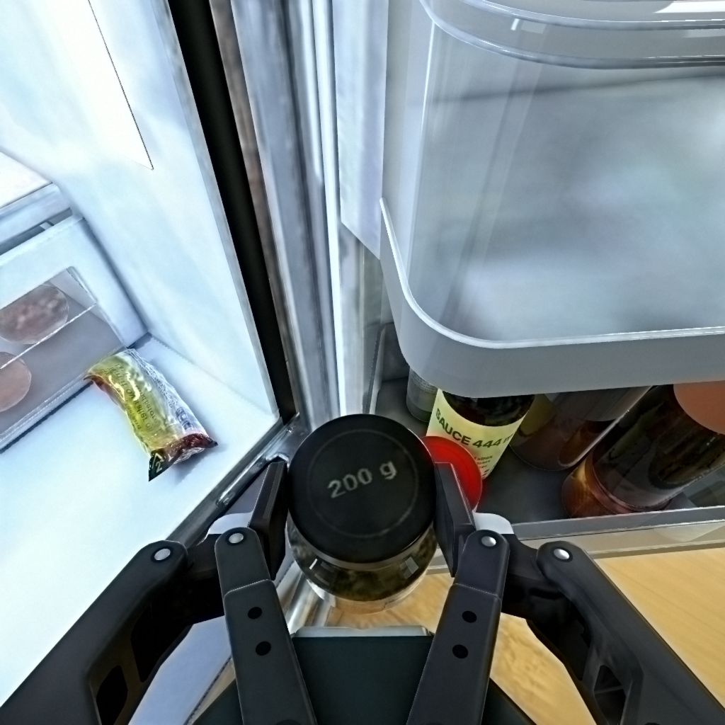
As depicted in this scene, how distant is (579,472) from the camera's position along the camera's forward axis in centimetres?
36.0

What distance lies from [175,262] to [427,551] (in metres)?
0.295

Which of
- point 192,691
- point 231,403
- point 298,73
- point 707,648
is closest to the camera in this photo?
point 298,73

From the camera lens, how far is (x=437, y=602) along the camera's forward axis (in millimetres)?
1163

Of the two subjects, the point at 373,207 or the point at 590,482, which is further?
the point at 590,482

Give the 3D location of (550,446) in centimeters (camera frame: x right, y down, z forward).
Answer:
(15.5, 6.9, 36.9)

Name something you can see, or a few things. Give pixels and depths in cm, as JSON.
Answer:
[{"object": "snack pack", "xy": [168, 415], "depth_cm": 44.5}]

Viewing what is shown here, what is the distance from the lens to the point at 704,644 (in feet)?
3.643

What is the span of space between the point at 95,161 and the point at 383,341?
260mm

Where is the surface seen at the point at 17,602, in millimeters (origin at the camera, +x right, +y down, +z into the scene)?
(-292, 203, 378)

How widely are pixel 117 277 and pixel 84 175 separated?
0.136 m

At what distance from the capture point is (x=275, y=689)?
0.083 m

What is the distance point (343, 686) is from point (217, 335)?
0.364 meters

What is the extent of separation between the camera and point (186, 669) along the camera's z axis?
385mm

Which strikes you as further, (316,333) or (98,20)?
(316,333)

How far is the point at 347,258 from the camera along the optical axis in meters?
0.211

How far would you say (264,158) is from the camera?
0.216 meters

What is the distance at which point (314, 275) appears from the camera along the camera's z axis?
0.927ft
